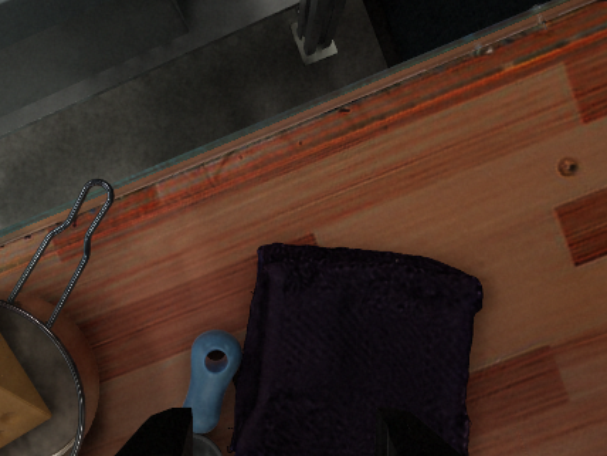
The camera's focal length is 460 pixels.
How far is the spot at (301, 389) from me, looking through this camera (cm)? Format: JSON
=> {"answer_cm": 20.8}
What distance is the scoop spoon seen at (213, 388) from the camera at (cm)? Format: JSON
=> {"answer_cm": 20.5}
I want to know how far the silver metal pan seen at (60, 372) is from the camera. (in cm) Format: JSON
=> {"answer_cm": 21.7}
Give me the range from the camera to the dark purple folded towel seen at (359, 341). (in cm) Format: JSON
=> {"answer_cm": 21.2}
